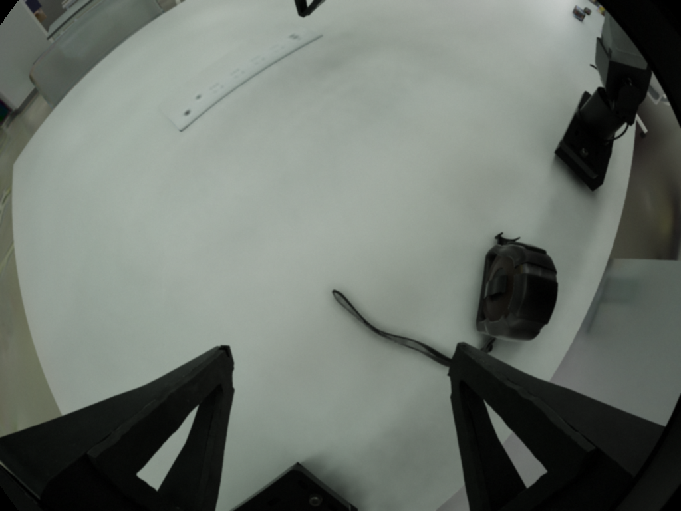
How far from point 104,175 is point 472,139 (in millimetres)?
558

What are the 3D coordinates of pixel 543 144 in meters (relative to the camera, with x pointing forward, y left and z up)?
(0.317, -0.297, 0.163)

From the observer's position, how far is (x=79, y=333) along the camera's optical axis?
0.270 metres

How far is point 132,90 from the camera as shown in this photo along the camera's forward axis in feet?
1.302

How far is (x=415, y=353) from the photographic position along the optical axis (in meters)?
0.254

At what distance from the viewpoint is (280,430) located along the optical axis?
238mm

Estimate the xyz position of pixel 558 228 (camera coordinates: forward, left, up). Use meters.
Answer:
(0.282, -0.275, 0.034)

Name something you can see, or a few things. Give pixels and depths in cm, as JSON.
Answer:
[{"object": "rectangular panel", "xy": [248, 56], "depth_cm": 38.6}, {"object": "black rounded gadget", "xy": [522, 278], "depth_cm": 18.7}]

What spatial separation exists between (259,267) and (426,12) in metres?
0.600

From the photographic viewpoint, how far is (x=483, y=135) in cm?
32.1

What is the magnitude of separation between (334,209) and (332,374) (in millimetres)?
168

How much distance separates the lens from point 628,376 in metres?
0.167

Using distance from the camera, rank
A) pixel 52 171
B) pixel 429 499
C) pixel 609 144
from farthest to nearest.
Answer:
pixel 52 171, pixel 609 144, pixel 429 499

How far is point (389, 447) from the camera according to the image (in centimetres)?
22.9

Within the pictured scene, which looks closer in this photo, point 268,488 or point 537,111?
point 268,488

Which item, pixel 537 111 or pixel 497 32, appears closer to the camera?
pixel 537 111

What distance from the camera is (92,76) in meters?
0.454

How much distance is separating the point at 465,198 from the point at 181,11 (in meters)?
0.888
